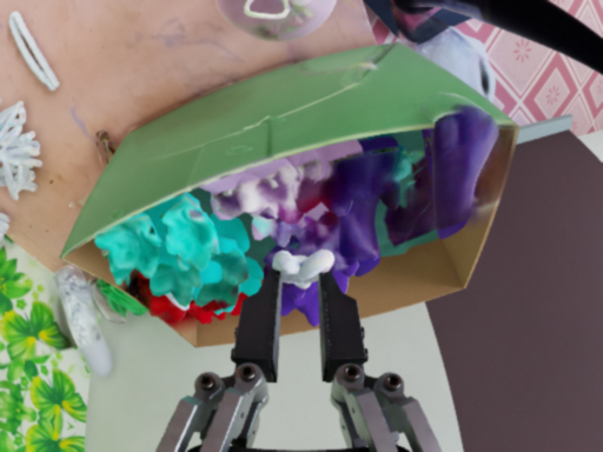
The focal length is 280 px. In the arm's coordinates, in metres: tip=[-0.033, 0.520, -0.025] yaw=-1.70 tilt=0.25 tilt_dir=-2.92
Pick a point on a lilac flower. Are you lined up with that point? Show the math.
Lilac flower: pixel (252, 188)
Spot straight below the gripper: (295, 220)
Gap right in the picture: about -0.020 m
Gap up in the picture: about 0.031 m
Picture right, in the arm's axes = (cos(yaw), sin(yaw)) = (cos(-1.70), sin(-1.70)) = (-0.129, -0.992)
Picture up, in the arm's axes = (-sin(yaw), cos(yaw)) = (0.992, -0.129)
Move = gap right * picture right + gap up * picture up = -0.020 * (-0.129, -0.992) + 0.031 * (0.992, -0.129) = (0.033, 0.016) m
Goal = tip + move = (-0.033, 0.520) + (0.033, 0.016) = (0.000, 0.536) m
Length of the move = sqrt(0.033^2 + 0.016^2) = 0.037 m
Lined up (within 0.02 m)? 0.037 >= 0.02, so no
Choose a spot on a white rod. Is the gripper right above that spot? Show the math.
White rod: pixel (7, 120)
Spot straight below the gripper: (295, 220)
Gap right in the picture: about -0.280 m
Gap up in the picture: about 0.073 m
Picture right, in the arm's axes = (cos(yaw), sin(yaw)) = (cos(-1.70), sin(-1.70)) = (-0.129, -0.992)
Picture up, in the arm's axes = (-sin(yaw), cos(yaw)) = (0.992, -0.129)
Move = gap right * picture right + gap up * picture up = -0.280 * (-0.129, -0.992) + 0.073 * (0.992, -0.129) = (0.109, 0.268) m
Goal = tip + move = (-0.033, 0.520) + (0.109, 0.268) = (0.076, 0.788) m
Length of the move = sqrt(0.109^2 + 0.268^2) = 0.289 m
Lined up (within 0.02 m)? 0.289 >= 0.02, so no
